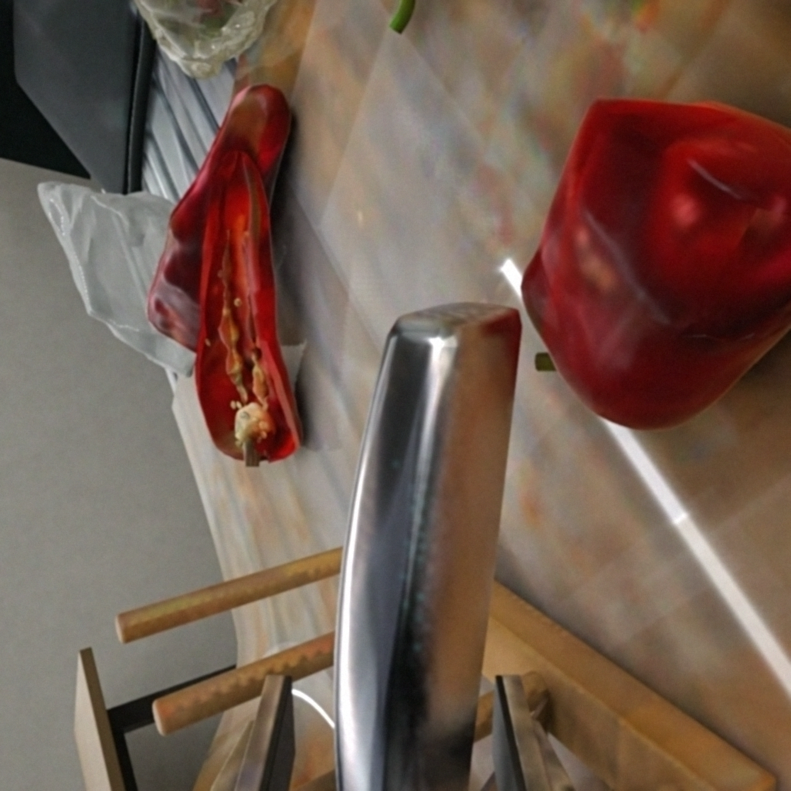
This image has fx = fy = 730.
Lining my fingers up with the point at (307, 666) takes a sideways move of 0.024 metres to the left.
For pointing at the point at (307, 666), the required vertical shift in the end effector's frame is down.
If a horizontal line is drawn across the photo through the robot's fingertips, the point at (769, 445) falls above it.
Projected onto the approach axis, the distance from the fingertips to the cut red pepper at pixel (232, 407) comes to 0.221 metres.
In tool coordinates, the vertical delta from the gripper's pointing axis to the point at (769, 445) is 0.055 metres up.
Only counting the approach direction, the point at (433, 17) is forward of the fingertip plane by 0.116 metres.
